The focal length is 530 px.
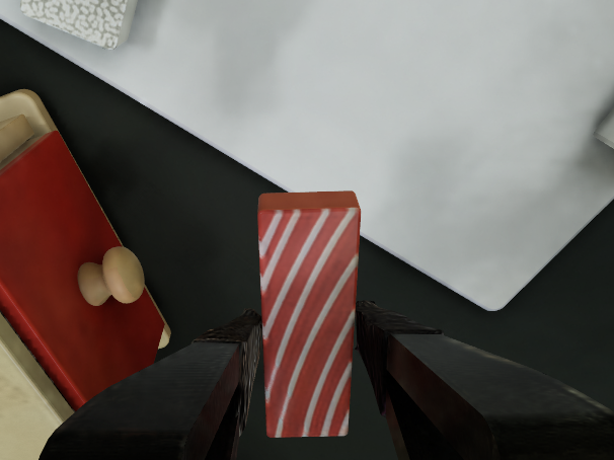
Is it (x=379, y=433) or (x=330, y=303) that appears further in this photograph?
(x=379, y=433)

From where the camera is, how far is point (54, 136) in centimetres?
22.8

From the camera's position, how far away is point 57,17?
0.197 m

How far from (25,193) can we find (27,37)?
76 mm

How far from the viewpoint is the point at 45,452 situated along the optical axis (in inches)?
2.80

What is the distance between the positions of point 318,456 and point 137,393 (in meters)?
0.299

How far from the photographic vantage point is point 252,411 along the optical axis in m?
0.335

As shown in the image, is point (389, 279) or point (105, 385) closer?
point (105, 385)

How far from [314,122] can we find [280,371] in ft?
0.432

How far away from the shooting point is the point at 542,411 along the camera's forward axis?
0.078 meters

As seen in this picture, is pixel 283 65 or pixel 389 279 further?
pixel 389 279

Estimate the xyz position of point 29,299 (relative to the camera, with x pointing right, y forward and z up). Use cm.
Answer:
(-9.5, 17.9, -2.4)

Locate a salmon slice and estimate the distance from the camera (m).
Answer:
[299, 250], 0.128 m

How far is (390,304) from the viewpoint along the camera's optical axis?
302mm

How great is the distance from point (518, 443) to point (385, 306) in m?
0.230

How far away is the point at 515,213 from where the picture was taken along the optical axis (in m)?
0.272

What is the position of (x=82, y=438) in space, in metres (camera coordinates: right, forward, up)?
(-0.031, 0.073, -0.029)

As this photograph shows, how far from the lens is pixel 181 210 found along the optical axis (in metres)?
0.267
